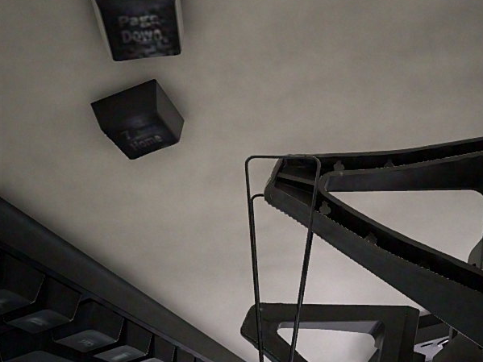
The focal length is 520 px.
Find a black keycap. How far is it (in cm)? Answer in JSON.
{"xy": [147, 119], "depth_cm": 12.4}
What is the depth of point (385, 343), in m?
0.218
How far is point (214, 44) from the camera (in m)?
0.121
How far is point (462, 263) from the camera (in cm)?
11.4
